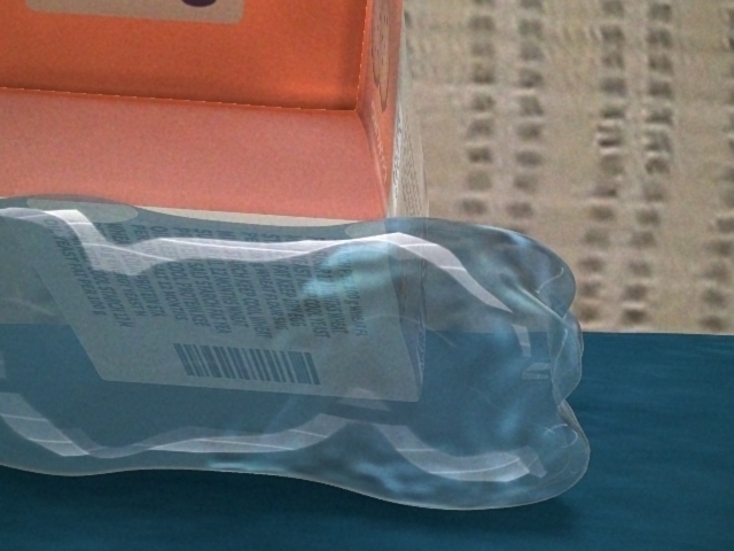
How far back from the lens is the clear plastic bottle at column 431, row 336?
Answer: 556 millimetres
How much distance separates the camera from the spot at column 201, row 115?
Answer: 534 millimetres
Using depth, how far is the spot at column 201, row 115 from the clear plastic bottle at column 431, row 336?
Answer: 67 millimetres
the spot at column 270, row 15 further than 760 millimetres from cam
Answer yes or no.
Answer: No
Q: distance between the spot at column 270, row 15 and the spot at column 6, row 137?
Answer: 64 millimetres
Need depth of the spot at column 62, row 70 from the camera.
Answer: 531 millimetres
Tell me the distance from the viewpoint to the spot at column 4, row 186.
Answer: 588 millimetres
